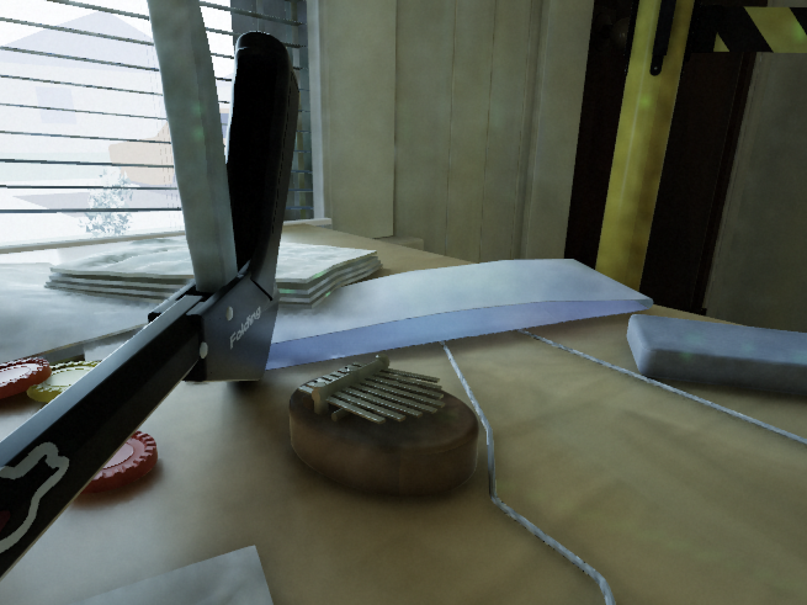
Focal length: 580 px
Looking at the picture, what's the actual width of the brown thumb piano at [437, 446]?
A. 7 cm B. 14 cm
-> A. 7 cm
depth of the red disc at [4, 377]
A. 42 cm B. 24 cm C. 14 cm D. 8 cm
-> B. 24 cm
